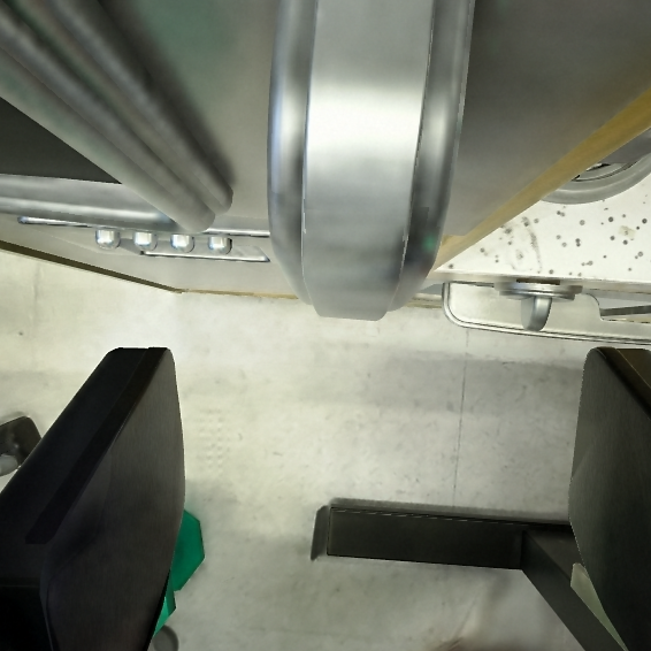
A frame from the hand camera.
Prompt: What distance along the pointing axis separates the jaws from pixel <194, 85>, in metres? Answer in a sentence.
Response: Moving straight along its axis, the tool tip reaches the level of pixel <194, 85> after 0.045 m.

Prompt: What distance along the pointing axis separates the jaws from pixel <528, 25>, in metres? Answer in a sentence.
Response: Moving straight along its axis, the tool tip reaches the level of pixel <528, 25> after 0.016 m.

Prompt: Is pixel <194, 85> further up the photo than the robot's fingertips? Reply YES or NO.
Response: YES.

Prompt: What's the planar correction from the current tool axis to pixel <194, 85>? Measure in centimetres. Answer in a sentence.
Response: The sideways and vertical offset from the gripper's axis to pixel <194, 85> is 2.6 cm to the left and 3.5 cm up.

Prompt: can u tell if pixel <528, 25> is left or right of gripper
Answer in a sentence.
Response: To center on pixel <528, 25>, the arm must translate right.

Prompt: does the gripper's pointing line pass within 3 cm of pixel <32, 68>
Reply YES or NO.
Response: NO

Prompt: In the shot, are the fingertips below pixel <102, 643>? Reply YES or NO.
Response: NO.

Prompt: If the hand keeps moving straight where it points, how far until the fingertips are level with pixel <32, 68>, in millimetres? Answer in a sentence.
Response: Along the gripper's pointing direction, pixel <32, 68> lies ahead of the fingertips by 11 mm.

